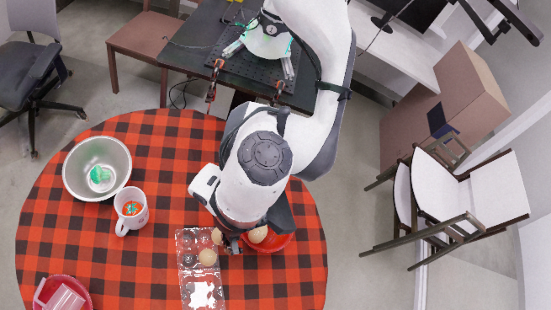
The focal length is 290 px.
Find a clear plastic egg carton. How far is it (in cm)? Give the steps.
Pixel: (195, 283)
Opposite edges: (178, 273), (220, 268)
Size in the image = √((220 − 178)² + (273 − 268)²) = 42 px
True size ≈ 10.6 cm
Distance = focal length × true size ÷ size in the image = 290 × 10.6 ÷ 42 = 73.2 cm
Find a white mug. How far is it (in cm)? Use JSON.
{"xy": [124, 192], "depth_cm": 66.4}
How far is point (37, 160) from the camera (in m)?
1.367
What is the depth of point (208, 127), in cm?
91.6
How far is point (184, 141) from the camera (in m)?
0.867
